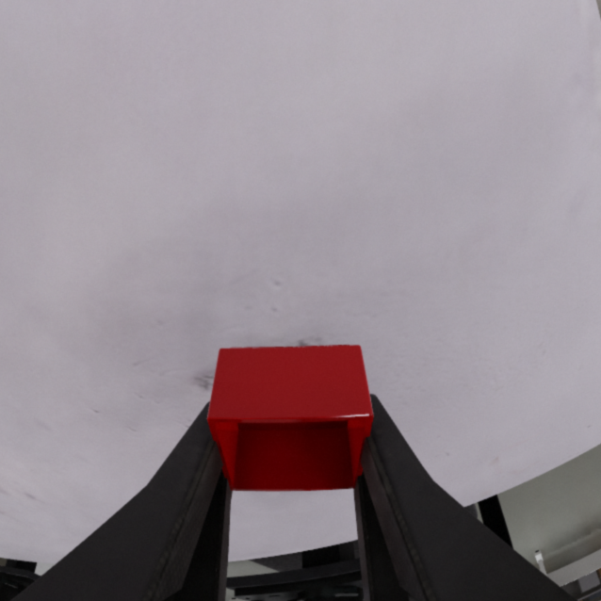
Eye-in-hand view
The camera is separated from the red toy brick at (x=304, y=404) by 8 cm.
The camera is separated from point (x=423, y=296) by 14 cm.
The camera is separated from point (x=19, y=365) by 15 cm.
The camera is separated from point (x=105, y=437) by 18 cm.
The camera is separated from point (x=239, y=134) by 10 cm.
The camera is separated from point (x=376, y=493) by 7 cm.
